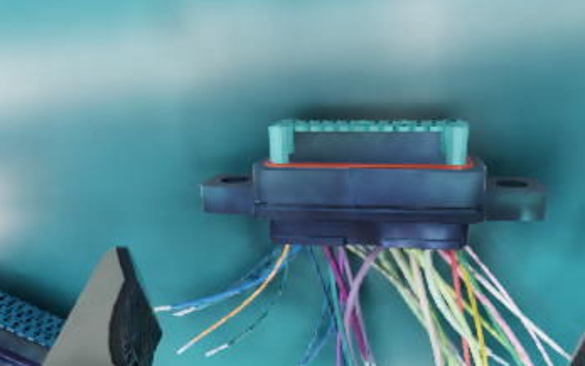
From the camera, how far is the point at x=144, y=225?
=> The distance from the camera to the point at x=144, y=225 is 6.9in.
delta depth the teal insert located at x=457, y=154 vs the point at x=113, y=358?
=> The teal insert located at x=457, y=154 is more remote from the camera than the point at x=113, y=358 by 0.8in.
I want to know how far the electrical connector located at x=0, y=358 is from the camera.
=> The range from the camera to the electrical connector located at x=0, y=358 is 7.2in.
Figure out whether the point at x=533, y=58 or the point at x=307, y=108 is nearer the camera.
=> Between the point at x=307, y=108 and the point at x=533, y=58, the one that comes first in depth is the point at x=533, y=58.
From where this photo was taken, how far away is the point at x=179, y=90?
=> In camera coordinates, the point at x=179, y=90 has a depth of 5.9in.
